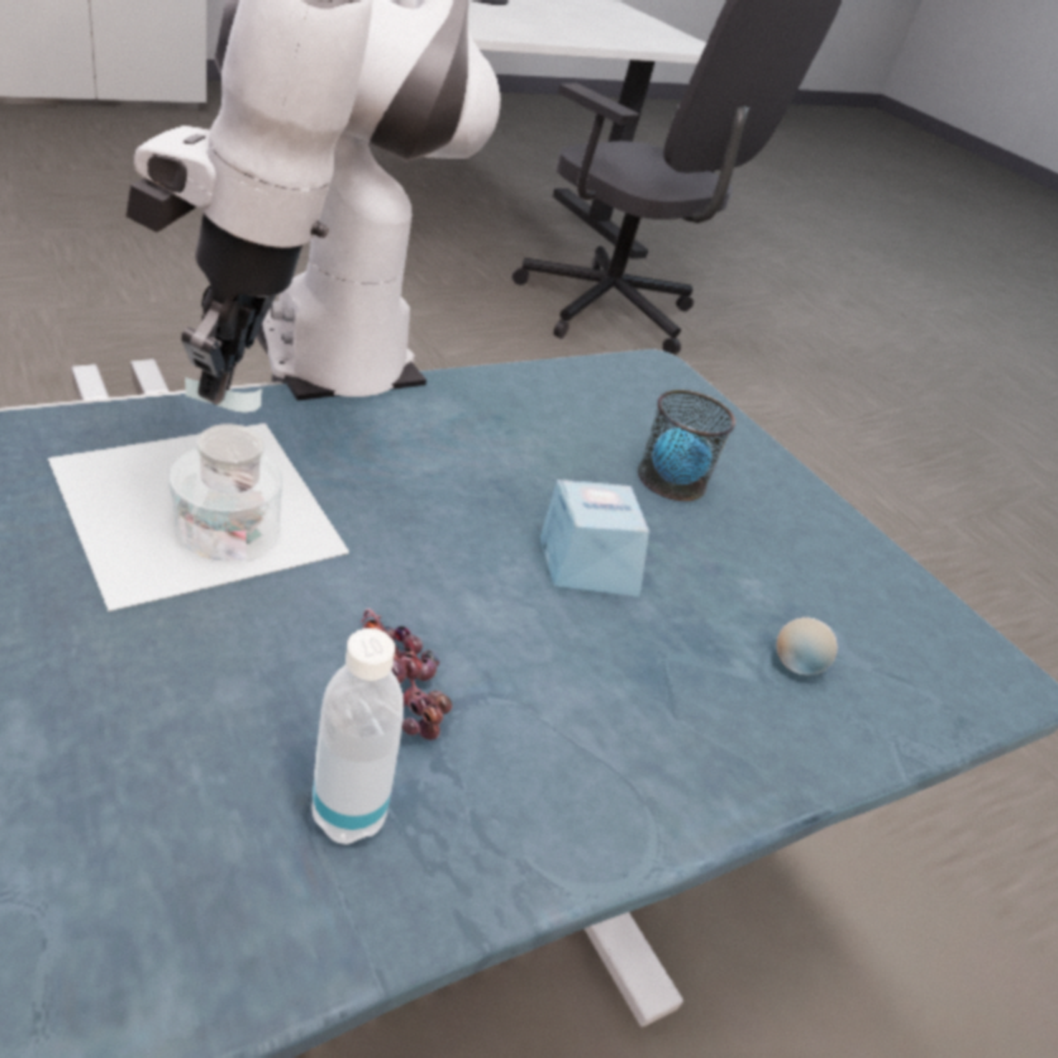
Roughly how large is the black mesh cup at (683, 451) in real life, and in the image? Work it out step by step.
Actual span ≈ 12.9 cm
Endpoints: (667, 499), (703, 393)
Span in pixels = sqrt((703 - 667)^2 + (499 - 393)^2) = 112 px
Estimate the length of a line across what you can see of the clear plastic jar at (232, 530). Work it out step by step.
Actual span ≈ 9.3 cm
Endpoints: (177, 531), (279, 530)
Span in pixels = sqrt((279 - 177)^2 + (531 - 530)^2) = 102 px
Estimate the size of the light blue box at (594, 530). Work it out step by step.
Actual span ≈ 10.8 cm
Endpoints: (587, 590), (601, 482)
Span in pixels = sqrt((601 - 587)^2 + (590 - 482)^2) = 109 px
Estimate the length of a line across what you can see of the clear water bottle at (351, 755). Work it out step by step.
Actual span ≈ 5.4 cm
Endpoints: (317, 751), (396, 761)
Span in pixels = sqrt((396 - 317)^2 + (761 - 751)^2) = 80 px
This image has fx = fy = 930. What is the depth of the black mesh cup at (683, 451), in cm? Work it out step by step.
Distance = focal length * actual span / span in pixels = 930 * 12.9 / 112 = 107.1 cm
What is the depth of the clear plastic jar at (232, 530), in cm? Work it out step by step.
Distance = focal length * actual span / span in pixels = 930 * 9.3 / 102 = 84.8 cm
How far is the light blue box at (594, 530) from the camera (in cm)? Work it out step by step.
Distance = focal length * actual span / span in pixels = 930 * 10.8 / 109 = 92.1 cm
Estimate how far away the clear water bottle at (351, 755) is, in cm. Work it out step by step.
Distance = focal length * actual span / span in pixels = 930 * 5.4 / 80 = 62.8 cm
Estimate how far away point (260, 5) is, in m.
0.56
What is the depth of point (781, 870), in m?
1.59
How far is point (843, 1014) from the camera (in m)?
1.41
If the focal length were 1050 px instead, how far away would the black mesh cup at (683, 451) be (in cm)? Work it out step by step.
Distance = focal length * actual span / span in pixels = 1050 * 12.9 / 112 = 120.9 cm
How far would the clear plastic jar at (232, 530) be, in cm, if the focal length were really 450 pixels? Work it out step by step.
Distance = focal length * actual span / span in pixels = 450 * 9.3 / 102 = 41.0 cm
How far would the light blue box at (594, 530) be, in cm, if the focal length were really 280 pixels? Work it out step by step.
Distance = focal length * actual span / span in pixels = 280 * 10.8 / 109 = 27.7 cm
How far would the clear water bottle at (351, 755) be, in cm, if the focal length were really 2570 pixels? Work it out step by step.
Distance = focal length * actual span / span in pixels = 2570 * 5.4 / 80 = 173.5 cm
